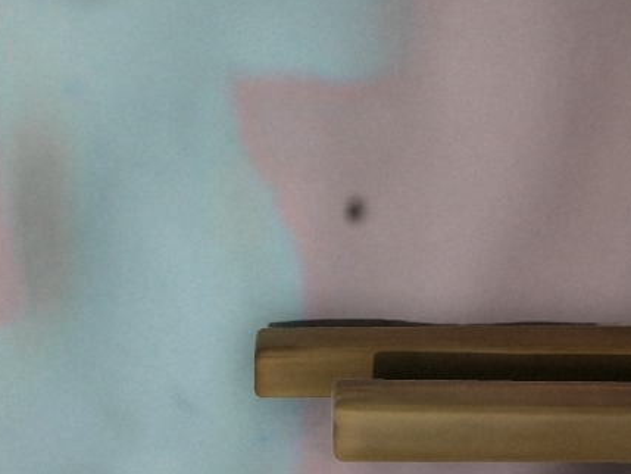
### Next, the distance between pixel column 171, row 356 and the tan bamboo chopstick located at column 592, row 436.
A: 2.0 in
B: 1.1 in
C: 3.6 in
A

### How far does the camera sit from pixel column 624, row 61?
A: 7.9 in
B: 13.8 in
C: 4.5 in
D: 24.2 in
C

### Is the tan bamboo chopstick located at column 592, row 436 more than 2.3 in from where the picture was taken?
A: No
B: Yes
B

